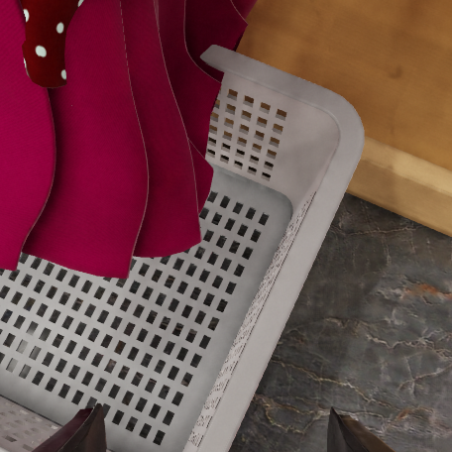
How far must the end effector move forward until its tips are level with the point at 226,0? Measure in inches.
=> 12 in.
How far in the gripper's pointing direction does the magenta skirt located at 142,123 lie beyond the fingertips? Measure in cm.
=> 15 cm.
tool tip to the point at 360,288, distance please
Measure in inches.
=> 12 in.
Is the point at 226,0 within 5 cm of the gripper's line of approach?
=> Yes.
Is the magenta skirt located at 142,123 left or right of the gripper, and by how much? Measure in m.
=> 0.03 m to the left.
